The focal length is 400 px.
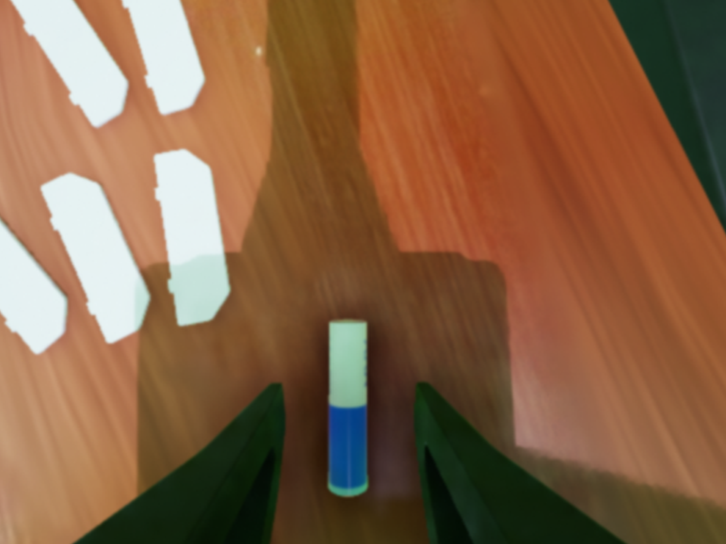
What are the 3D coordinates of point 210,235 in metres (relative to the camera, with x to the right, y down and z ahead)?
(-0.046, -0.011, 0.115)

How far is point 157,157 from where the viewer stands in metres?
0.116

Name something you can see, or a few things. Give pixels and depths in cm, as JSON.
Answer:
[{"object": "white battery cover", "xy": [188, 212], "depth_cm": 11.5}]

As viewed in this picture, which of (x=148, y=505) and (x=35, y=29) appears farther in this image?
(x=35, y=29)

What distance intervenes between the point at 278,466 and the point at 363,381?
2.9 cm

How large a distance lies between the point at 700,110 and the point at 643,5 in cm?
6.9

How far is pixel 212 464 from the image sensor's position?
0.064 metres

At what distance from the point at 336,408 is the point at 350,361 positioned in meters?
0.013

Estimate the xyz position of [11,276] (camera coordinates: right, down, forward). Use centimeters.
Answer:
(-10.3, 0.1, 11.2)

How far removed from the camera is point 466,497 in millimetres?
64

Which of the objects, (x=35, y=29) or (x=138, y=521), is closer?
(x=138, y=521)

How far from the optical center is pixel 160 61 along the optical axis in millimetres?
118

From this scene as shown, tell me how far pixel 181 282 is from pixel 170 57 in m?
0.070

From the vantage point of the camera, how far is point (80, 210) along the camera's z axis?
0.114 m

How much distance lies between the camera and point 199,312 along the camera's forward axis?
0.113 metres

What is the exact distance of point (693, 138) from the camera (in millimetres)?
208

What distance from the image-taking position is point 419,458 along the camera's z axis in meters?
0.099

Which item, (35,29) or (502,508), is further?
(35,29)
